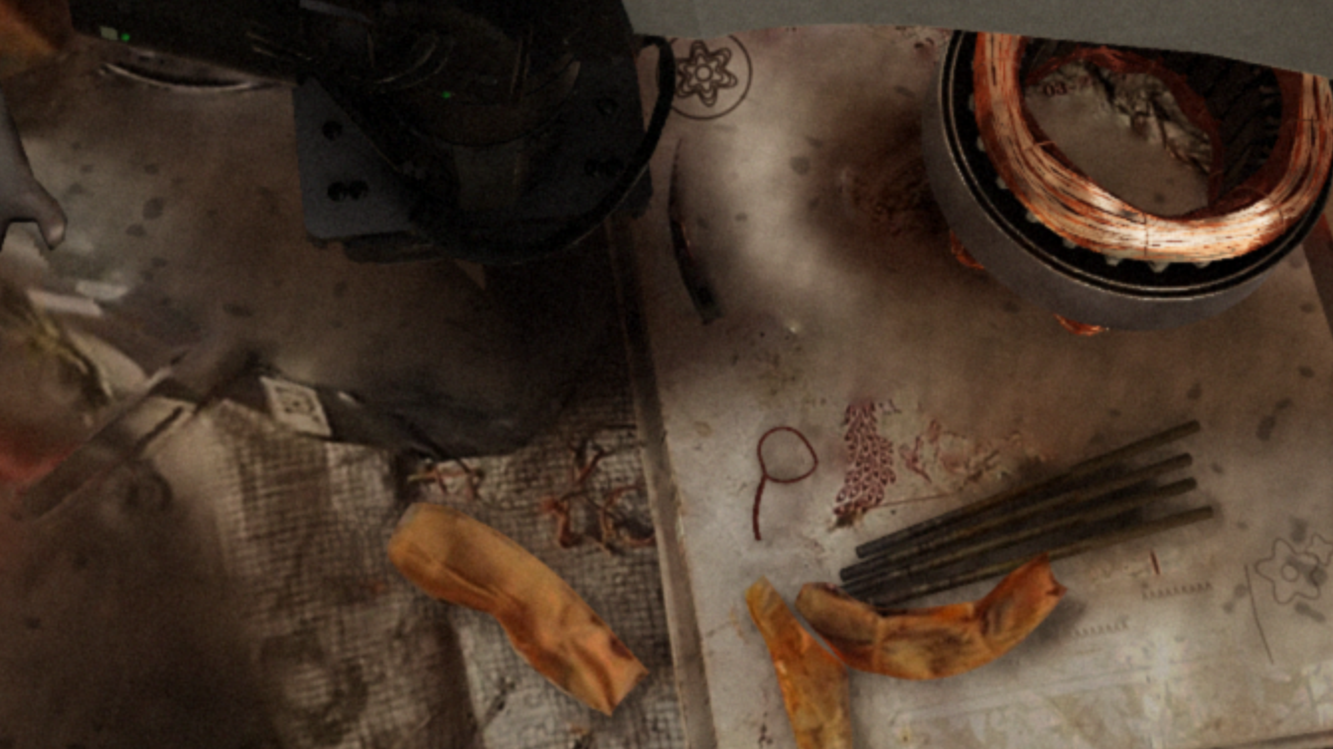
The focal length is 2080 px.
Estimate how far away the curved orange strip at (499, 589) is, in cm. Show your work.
True size ~ 9.1 cm
Edges: (401, 520), (635, 684)
Size in pixels = sqrt((635 - 401)**2 + (684 - 520)**2) = 286 px
Depth = focal length * true size / size in pixels = 2080 * 9.1 / 286 = 66.2 cm
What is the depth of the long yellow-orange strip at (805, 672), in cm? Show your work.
True size ~ 2.0 cm
Edges: (779, 682), (840, 661)
Size in pixels = sqrt((840 - 779)**2 + (682 - 661)**2) = 65 px
Depth = focal length * true size / size in pixels = 2080 * 2.0 / 65 = 64.0 cm
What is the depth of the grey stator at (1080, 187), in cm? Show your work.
True size ~ 12.6 cm
Edges: (926, 173), (1322, 210)
Size in pixels = sqrt((1322 - 926)**2 + (210 - 173)**2) = 398 px
Depth = focal length * true size / size in pixels = 2080 * 12.6 / 398 = 65.8 cm
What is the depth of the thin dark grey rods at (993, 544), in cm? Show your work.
True size ~ 12.3 cm
Edges: (844, 591), (1195, 482)
Size in pixels = sqrt((1195 - 844)**2 + (591 - 482)**2) = 368 px
Depth = focal length * true size / size in pixels = 2080 * 12.3 / 368 = 69.5 cm
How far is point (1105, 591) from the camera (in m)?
0.671
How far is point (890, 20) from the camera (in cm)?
45.2
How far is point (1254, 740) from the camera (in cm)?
66.5
